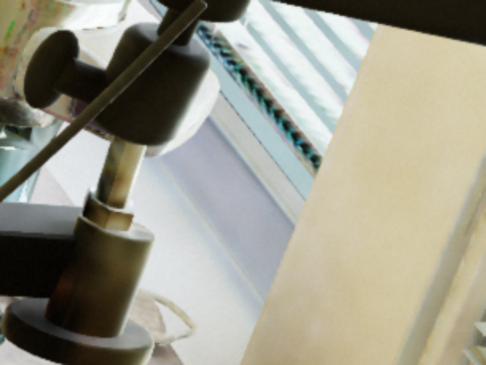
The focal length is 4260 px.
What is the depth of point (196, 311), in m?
2.27
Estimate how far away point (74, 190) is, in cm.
236.0
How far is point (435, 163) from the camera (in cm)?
205.3
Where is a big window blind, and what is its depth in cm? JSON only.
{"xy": [286, 112], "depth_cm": 227.9}
